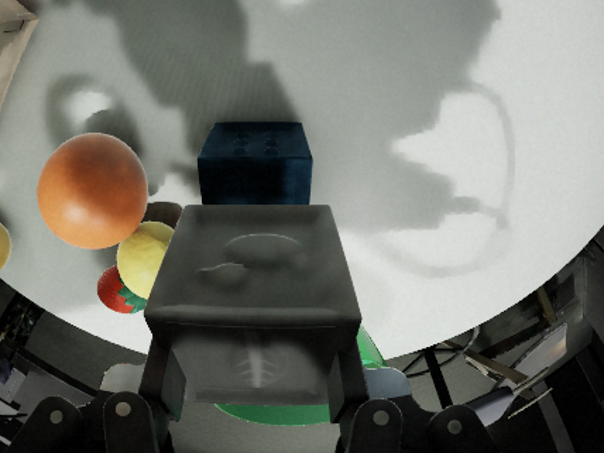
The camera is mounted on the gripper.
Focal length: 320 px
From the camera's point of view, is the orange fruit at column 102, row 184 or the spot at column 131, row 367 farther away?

The orange fruit at column 102, row 184.

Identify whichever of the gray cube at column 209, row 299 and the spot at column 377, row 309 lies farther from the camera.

The spot at column 377, row 309.

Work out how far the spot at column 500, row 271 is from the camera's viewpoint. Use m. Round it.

0.30m.

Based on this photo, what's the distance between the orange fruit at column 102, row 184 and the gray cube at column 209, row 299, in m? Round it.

0.10m.

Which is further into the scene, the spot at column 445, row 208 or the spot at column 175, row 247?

The spot at column 445, row 208.

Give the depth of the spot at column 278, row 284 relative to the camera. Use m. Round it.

0.09m.

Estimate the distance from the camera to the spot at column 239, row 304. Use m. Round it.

0.08m.

